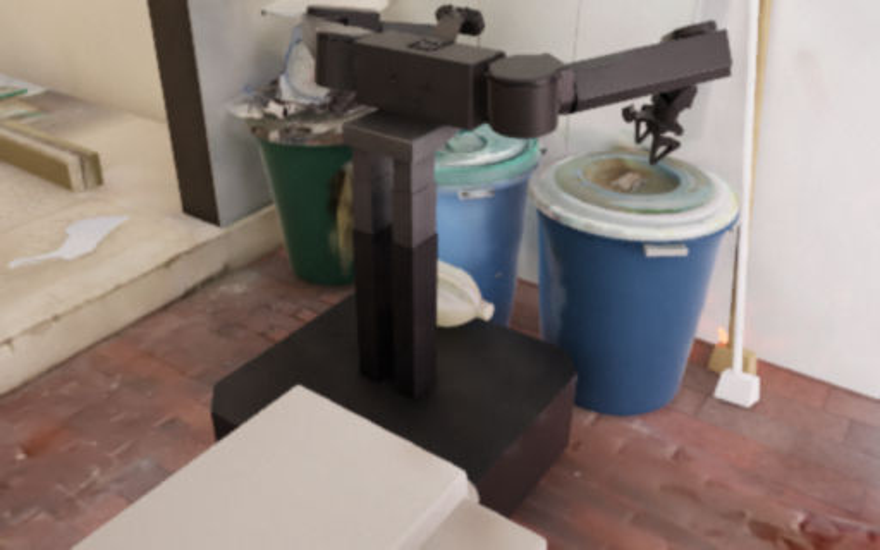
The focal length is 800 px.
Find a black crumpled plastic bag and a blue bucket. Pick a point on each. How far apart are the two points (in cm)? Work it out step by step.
Black crumpled plastic bag: at (336, 102), depth ≈ 223.3 cm
Blue bucket: at (629, 296), depth ≈ 175.5 cm
Gap in the image plane ≈ 88.6 cm
Depth gap = 223.3 - 175.5 = 47.8 cm
Straight-line distance = sqrt(gap in the image plane^2 + depth gap^2) = sqrt(88.6^2 + 47.8^2) = 100.7 cm
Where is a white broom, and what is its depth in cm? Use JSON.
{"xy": [731, 387], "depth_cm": 200.4}
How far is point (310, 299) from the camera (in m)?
2.420
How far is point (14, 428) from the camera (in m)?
1.908
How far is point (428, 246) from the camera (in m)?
1.500
